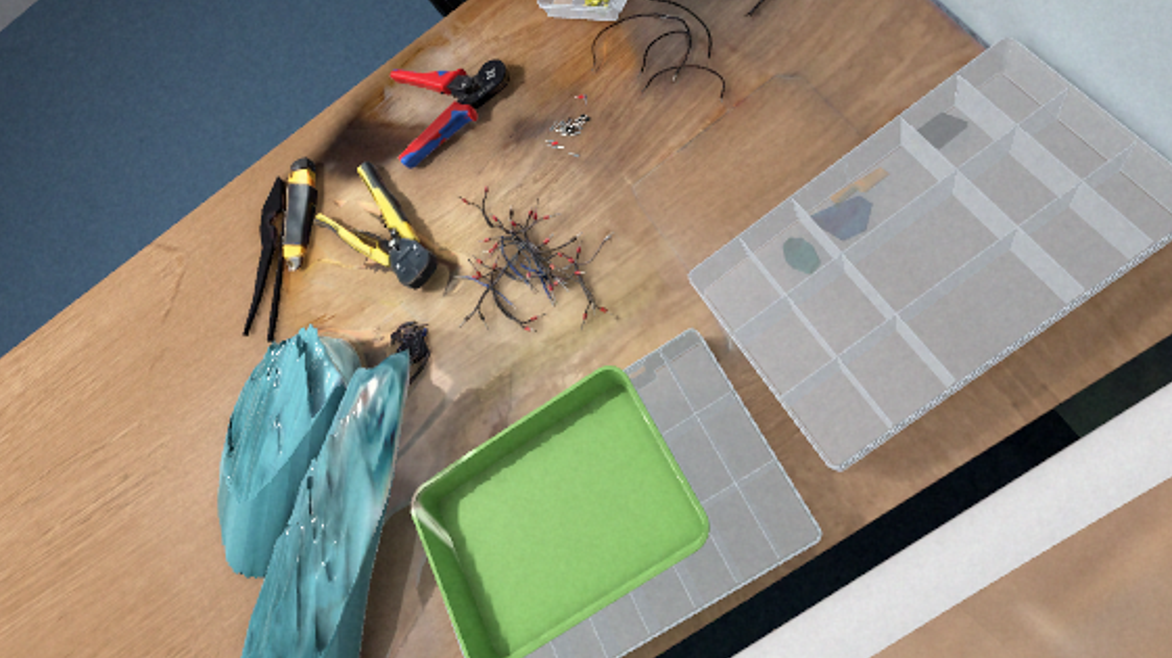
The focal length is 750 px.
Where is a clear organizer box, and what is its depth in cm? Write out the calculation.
Position in the image: (876, 285)
Edge pixels: (763, 380), (1115, 118)
Apparent span = sqrt((1115 - 763)^2 + (380 - 118)^2) = 439 px
Actual span ≈ 36.3 cm
Distance from the camera = focal length * actual span / apparent span = 750 * 36.3 / 439 = 62.0 cm
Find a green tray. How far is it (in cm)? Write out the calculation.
Position in the image: (577, 466)
Edge pixels: (438, 588), (668, 447)
Apparent span = sqrt((668 - 438)^2 + (588 - 447)^2) = 270 px
Actual span ≈ 24.3 cm
Distance from the camera = focal length * actual span / apparent span = 750 * 24.3 / 270 = 67.5 cm
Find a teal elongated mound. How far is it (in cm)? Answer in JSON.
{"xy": [303, 585], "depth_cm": 74.0}
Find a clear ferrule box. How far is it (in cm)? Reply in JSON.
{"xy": [560, 1], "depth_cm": 94.3}
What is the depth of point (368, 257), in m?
0.92
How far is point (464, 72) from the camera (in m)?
0.94
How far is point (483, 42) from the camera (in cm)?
96.7
